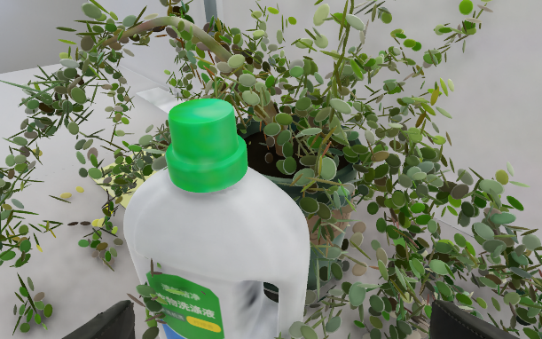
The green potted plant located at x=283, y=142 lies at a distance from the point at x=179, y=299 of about 0.13 metres.
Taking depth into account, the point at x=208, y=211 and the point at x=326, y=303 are 0.11 metres apart.
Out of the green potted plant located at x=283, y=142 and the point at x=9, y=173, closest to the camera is the green potted plant located at x=283, y=142.
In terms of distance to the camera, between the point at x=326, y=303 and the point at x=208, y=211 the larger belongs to the point at x=326, y=303.
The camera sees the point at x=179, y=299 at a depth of 0.19 metres.
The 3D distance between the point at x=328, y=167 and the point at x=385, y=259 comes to 0.08 metres.
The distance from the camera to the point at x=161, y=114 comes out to 0.73 metres.
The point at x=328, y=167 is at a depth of 0.18 metres.
